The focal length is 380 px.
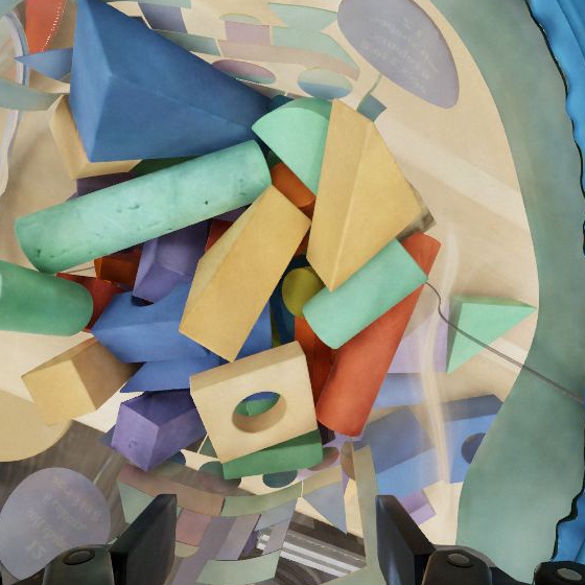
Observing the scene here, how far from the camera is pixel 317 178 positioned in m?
0.237

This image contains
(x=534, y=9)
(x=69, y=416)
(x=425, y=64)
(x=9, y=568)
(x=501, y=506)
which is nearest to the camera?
(x=534, y=9)

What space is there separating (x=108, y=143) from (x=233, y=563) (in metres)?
0.241

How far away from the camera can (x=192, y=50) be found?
20.3 centimetres

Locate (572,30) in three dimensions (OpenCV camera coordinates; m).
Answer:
(0.058, -0.054, 0.080)

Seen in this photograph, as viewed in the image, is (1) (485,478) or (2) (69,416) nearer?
(1) (485,478)

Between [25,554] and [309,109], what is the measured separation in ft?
0.905

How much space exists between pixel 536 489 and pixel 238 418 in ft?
0.612

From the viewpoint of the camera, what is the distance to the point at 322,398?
27.7 centimetres

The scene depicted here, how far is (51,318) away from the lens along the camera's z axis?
221 millimetres

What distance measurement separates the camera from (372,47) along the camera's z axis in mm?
162

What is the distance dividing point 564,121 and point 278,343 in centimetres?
27.0

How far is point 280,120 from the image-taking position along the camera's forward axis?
0.224 metres

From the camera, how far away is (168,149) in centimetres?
22.4

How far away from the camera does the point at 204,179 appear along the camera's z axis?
22.9 centimetres

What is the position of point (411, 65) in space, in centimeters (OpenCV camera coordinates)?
(4.9, -9.4, 15.8)
